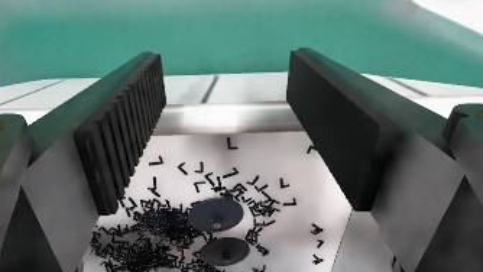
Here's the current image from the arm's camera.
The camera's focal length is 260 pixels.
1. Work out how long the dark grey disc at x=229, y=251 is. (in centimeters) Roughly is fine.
It's 6 cm long.
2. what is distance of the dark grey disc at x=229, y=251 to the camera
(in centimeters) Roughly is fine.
The camera is 33 cm from the dark grey disc at x=229, y=251.
